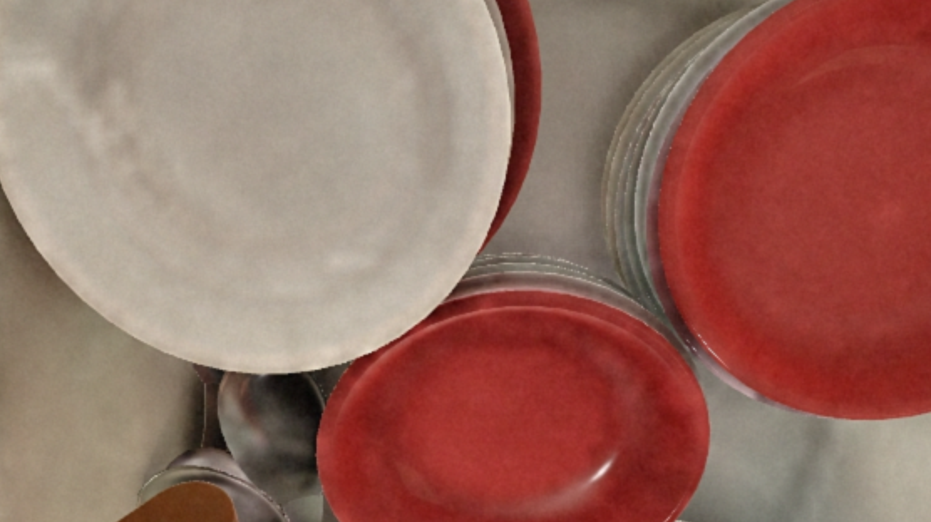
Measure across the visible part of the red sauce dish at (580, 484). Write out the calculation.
Real size: about 9.3 cm
Edges: (316, 441), (709, 441)
Size in the image = 709 - 316 = 393 px
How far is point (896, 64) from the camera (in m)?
0.166
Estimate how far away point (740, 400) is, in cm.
24.2
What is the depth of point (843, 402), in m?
0.172
